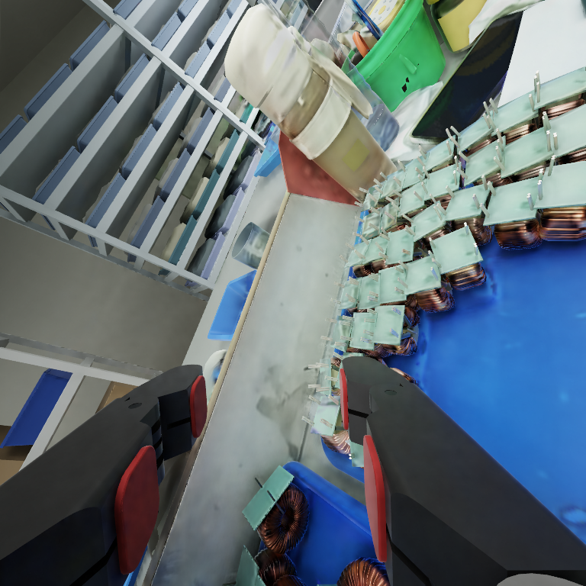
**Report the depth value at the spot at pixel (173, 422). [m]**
0.144

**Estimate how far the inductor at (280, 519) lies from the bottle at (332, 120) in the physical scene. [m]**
0.407

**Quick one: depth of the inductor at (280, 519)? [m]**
0.221

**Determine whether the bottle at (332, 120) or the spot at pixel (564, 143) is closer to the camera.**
spot at pixel (564, 143)

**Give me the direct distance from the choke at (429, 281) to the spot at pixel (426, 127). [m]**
0.252

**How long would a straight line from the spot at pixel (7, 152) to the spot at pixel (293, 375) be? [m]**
1.855

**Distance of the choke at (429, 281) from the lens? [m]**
0.197

